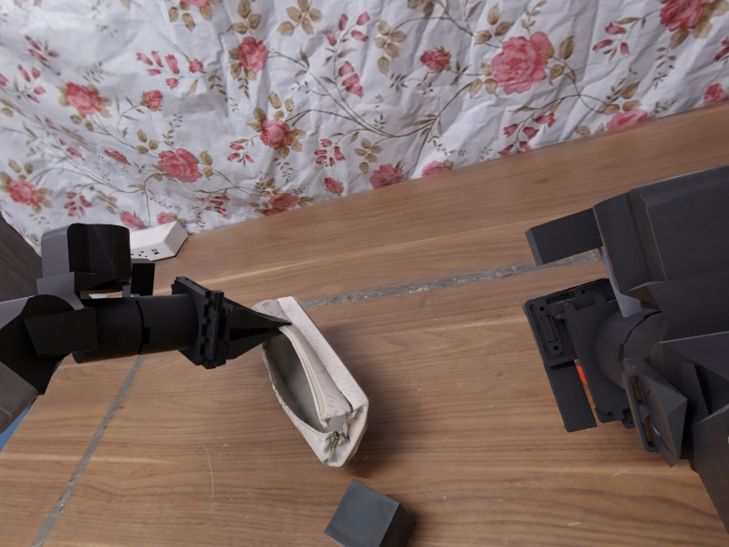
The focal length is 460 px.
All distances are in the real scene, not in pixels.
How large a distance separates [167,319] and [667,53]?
2.391ft

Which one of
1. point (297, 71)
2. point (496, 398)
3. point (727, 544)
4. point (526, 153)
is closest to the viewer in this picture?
point (727, 544)

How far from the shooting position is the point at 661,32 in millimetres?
642

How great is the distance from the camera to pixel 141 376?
72.9 centimetres

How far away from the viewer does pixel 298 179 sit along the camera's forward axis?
33.50 inches

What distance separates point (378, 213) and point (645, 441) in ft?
2.113

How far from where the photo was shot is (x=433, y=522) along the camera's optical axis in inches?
16.91

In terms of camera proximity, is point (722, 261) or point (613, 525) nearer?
point (722, 261)

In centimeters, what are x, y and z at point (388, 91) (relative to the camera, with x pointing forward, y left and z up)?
(71.6, -3.6, 28.0)

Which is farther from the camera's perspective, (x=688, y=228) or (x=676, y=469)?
(x=676, y=469)

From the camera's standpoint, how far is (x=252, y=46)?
26.66 inches

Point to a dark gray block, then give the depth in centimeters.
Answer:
(370, 534), 38.9 centimeters

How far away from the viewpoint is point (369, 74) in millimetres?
701

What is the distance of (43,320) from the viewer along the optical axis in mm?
322

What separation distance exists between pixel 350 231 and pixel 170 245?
1.375 ft

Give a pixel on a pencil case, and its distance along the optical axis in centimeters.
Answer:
[317, 377], 44.2 centimeters

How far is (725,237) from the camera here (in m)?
0.202

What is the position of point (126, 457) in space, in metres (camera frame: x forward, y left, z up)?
(0.618, 0.335, -0.258)

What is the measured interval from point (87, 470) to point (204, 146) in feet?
1.785
